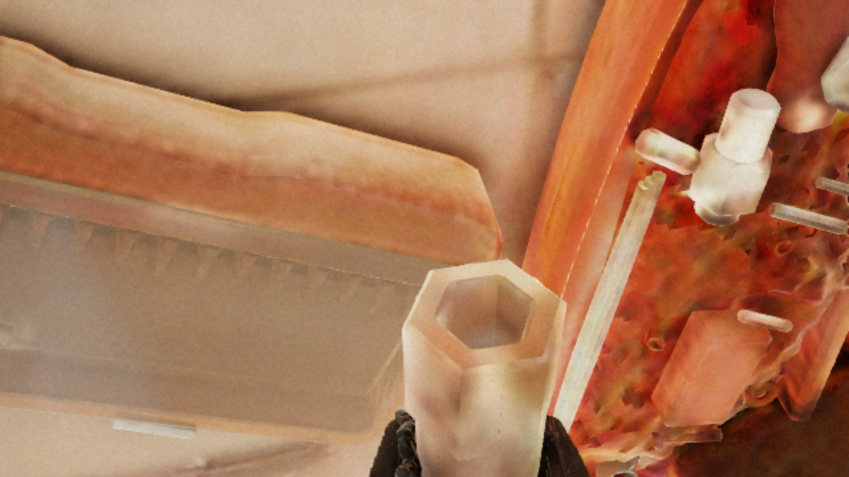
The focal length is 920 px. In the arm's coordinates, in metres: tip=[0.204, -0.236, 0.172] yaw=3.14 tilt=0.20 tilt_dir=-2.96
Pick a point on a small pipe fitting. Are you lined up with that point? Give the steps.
Small pipe fitting: pixel (738, 194)
Going straight down, the gripper lands at: (356, 19)
Gap right in the image ~ 0.086 m
Gap up in the image ~ -0.036 m
Image right, in the arm's axes = (cos(yaw), sin(yaw)) = (cos(3.14), sin(3.14)) = (-1.000, 0.002)
Image up, in the arm's axes = (-sin(yaw), cos(yaw)) = (-0.002, -1.000)
Move = gap right * image right + gap up * image up = 0.086 * (-1.000, 0.002) + (-0.036) * (-0.002, -1.000) = (-0.086, 0.036) m
Target = tip + move = (0.204, -0.236) + (-0.086, 0.036) = (0.118, -0.200) m
Length of the move = sqrt((-0.086)**2 + 0.036**2) = 0.093 m
Lined up (within 0.02 m)? 0.093 >= 0.02, so no
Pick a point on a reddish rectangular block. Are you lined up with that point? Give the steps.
Reddish rectangular block: pixel (714, 335)
Going straight down, the gripper lands at: (356, 19)
Gap right in the image ~ 0.092 m
Gap up in the image ~ -0.090 m
Image right, in the arm's axes = (cos(yaw), sin(yaw)) = (cos(3.14), sin(3.14)) = (-1.000, 0.002)
Image up, in the arm's axes = (-sin(yaw), cos(yaw)) = (-0.002, -1.000)
Move = gap right * image right + gap up * image up = 0.092 * (-1.000, 0.002) + (-0.090) * (-0.002, -1.000) = (-0.092, 0.090) m
Target = tip + move = (0.204, -0.236) + (-0.092, 0.090) = (0.112, -0.146) m
Length of the move = sqrt((-0.092)**2 + 0.090**2) = 0.129 m
Lined up (within 0.02 m)? 0.129 >= 0.02, so no
